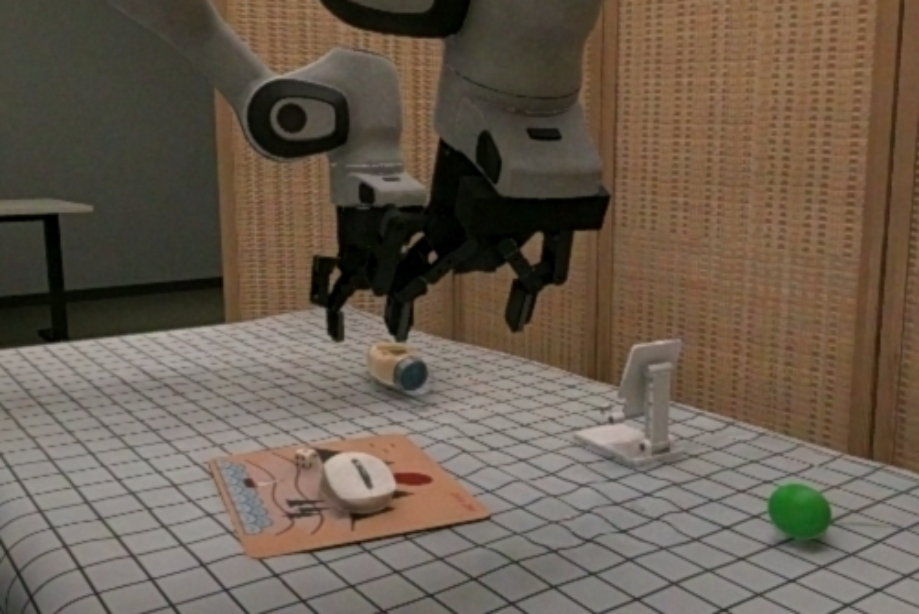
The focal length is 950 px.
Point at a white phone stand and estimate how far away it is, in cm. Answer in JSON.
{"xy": [637, 387], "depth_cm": 96.7}
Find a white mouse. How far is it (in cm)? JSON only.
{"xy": [361, 492], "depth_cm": 81.5}
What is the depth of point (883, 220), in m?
1.24
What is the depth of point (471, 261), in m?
0.66
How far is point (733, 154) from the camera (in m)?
1.40
